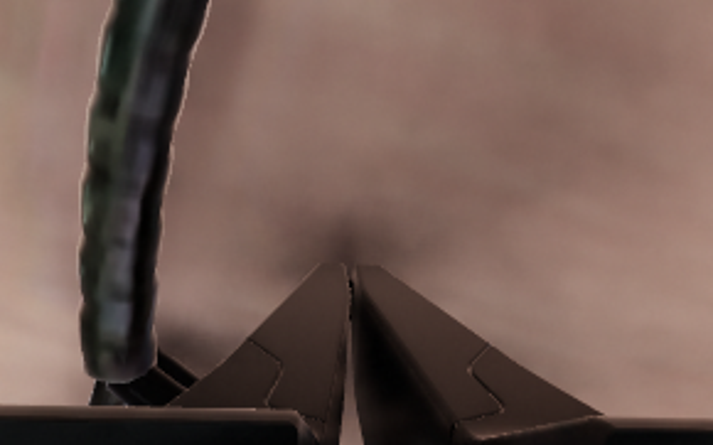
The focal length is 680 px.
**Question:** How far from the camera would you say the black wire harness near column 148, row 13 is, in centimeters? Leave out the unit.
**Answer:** 8.1

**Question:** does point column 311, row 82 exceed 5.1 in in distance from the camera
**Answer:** nope

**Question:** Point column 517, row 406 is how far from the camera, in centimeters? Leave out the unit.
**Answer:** 6.3

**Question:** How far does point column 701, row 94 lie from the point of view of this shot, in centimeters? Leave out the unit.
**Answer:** 10.6

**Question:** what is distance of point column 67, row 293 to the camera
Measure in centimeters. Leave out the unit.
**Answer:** 11.3

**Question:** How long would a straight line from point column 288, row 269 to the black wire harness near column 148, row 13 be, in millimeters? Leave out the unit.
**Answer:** 49

